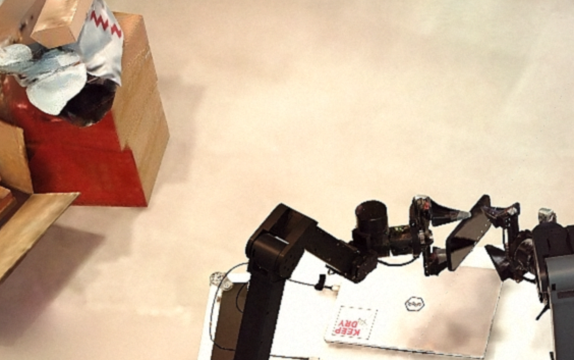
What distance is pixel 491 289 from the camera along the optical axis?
4000 mm

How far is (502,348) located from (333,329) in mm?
336

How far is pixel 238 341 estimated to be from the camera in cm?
365.8

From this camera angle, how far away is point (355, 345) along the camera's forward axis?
3960 mm

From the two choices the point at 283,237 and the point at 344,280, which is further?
the point at 344,280

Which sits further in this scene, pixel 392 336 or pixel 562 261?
pixel 392 336

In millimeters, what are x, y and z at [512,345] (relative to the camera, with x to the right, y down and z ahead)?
(440, 322, 3921)

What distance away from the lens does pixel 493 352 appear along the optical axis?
3.916 meters

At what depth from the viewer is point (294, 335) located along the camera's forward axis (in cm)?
402.0

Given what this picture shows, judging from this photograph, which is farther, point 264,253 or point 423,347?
point 423,347

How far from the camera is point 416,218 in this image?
384.7cm

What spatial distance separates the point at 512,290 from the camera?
4.020 metres

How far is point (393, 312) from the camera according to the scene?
13.105 ft

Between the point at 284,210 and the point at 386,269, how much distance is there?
518mm

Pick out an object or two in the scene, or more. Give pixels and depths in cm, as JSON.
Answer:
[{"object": "black phone", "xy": [476, 222], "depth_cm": 385.0}]

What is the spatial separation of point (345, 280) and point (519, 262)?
1.478ft

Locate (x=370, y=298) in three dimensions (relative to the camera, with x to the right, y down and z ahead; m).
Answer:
(0.168, 0.237, 4.029)

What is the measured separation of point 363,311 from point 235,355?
424 millimetres
